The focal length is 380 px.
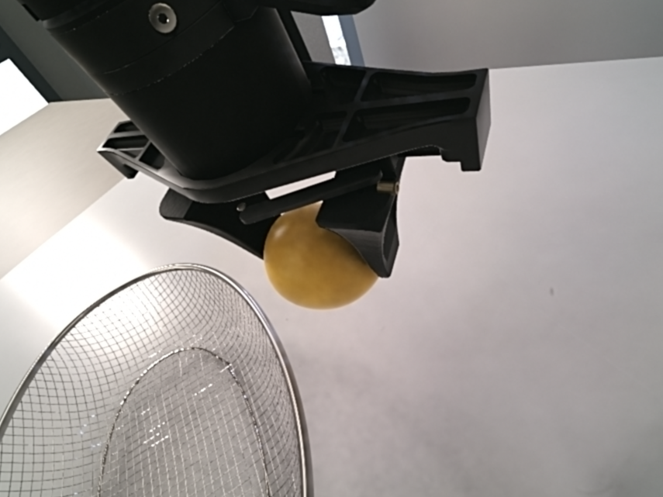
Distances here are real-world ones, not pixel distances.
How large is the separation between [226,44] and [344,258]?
0.10m

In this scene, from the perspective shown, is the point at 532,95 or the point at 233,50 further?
the point at 532,95

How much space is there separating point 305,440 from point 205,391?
0.15m

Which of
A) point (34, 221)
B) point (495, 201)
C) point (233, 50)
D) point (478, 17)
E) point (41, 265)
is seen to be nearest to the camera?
point (233, 50)

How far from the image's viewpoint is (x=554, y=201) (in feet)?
1.08

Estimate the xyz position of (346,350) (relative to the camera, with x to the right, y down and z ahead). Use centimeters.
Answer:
(1.1, 8.0, 29.0)

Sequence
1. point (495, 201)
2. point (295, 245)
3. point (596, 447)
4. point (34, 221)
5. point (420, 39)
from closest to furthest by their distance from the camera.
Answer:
point (295, 245)
point (596, 447)
point (495, 201)
point (34, 221)
point (420, 39)

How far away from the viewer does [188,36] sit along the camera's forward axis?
0.09 m

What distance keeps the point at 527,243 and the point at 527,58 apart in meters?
0.77

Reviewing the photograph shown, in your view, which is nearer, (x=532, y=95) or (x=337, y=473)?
(x=337, y=473)

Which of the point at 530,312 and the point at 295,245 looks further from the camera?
the point at 530,312

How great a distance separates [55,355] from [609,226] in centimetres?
53.9

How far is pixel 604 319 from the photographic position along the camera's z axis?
248 millimetres

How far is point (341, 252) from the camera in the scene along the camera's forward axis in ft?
0.57

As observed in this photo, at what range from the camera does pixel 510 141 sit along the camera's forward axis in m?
0.41

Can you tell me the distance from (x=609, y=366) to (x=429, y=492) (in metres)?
0.13

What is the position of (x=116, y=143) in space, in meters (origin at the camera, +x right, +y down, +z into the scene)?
(-0.101, -0.049, 0.178)

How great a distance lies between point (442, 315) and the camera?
0.29 m

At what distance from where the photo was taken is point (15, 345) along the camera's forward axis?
0.43 m

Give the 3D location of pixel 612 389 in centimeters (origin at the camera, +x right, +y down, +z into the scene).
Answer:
(16.1, 8.2, 21.8)

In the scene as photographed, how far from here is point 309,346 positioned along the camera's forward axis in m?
0.30

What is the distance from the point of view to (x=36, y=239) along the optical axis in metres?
0.65

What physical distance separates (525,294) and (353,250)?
16.9cm
